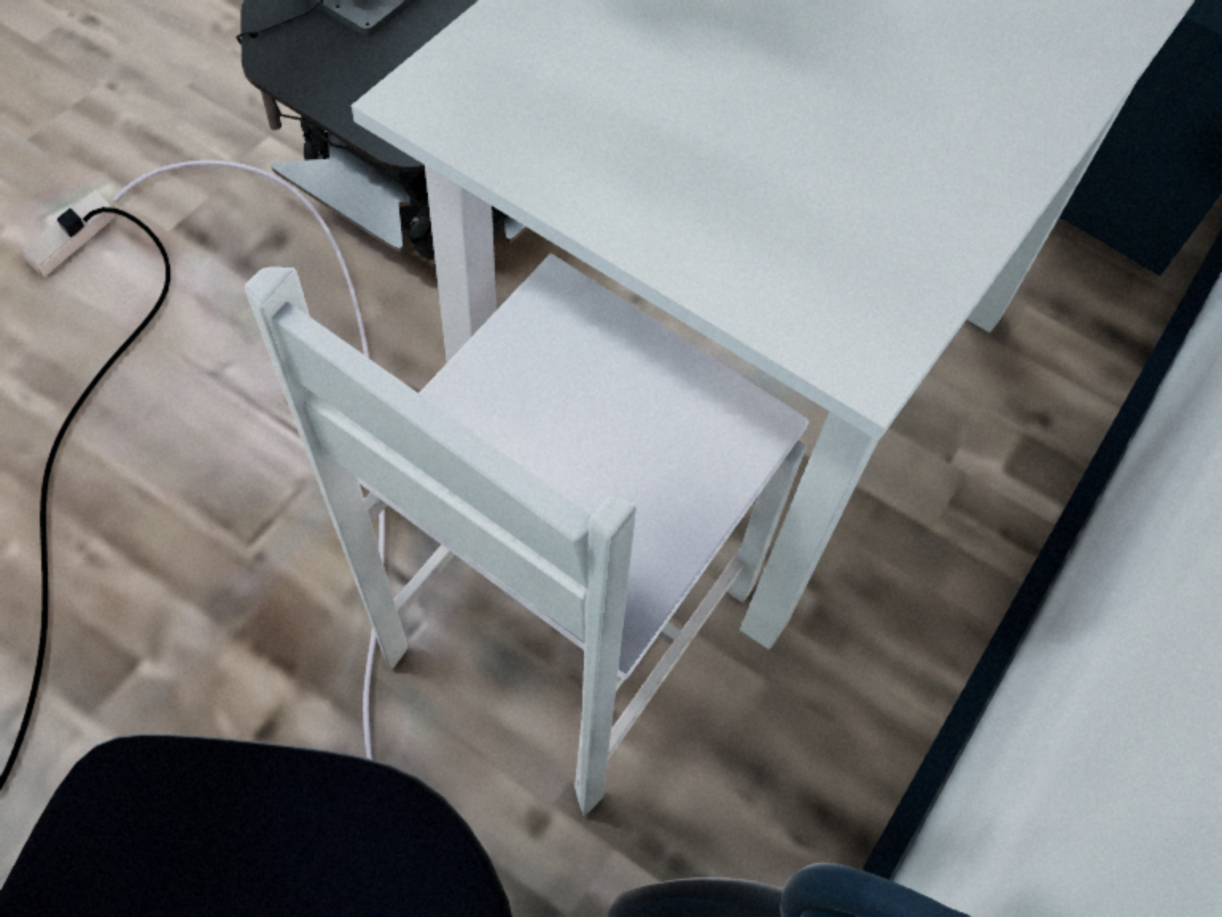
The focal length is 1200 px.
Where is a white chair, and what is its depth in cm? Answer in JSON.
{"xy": [505, 470], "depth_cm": 89.1}
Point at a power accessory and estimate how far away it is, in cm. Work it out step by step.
Location: (67, 228)
Opposite edges: (30, 265), (106, 200)
Span in the image = √((106 − 30)² + (265 − 200)²) = 100 px
Actual span ≈ 16.7 cm
Distance = focal length × actual span ÷ span in the image = 1200 × 16.7 ÷ 100 = 200.4 cm
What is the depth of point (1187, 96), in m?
1.839
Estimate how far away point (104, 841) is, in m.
1.109
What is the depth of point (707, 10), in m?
1.283
